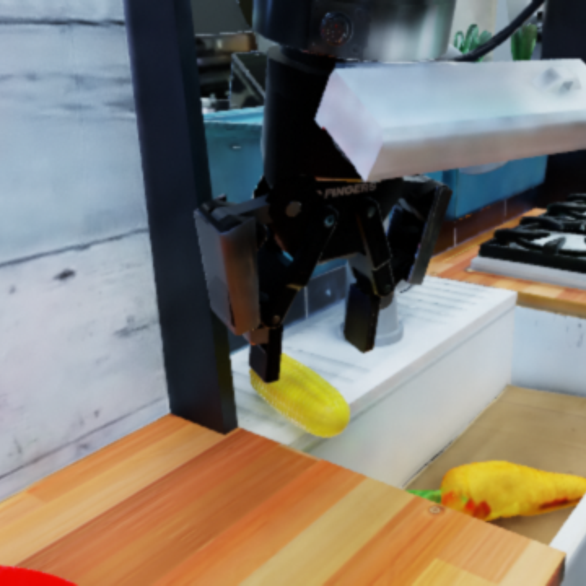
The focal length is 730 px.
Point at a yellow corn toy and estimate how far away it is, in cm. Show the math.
Pixel: (321, 417)
Endpoints: (283, 416), (316, 372)
Size in the image = √((316 − 283)² + (416 − 372)²) = 55 px
True size ≈ 3.2 cm
Distance = focal length × true size / size in the image = 730 × 3.2 / 55 = 42.5 cm
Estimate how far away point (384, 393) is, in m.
0.496
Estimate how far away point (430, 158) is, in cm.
25.5
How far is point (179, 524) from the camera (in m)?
0.347
